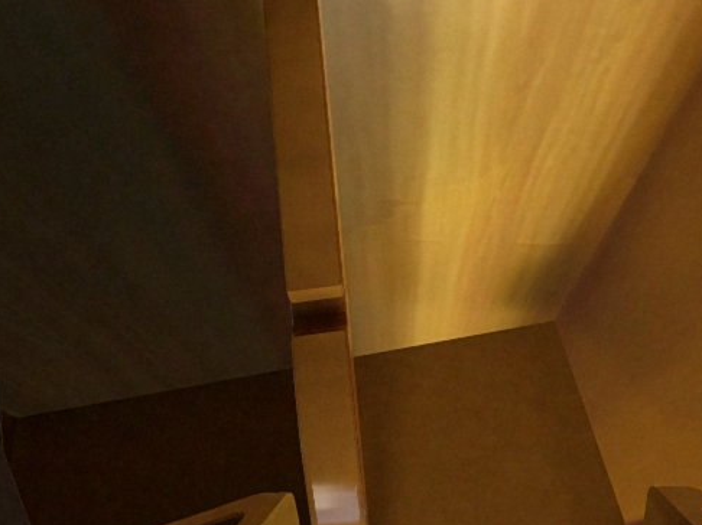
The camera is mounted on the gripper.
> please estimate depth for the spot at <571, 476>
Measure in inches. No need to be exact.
44
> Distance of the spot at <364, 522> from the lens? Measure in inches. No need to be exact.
6
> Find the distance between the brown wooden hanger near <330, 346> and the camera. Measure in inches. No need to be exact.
6
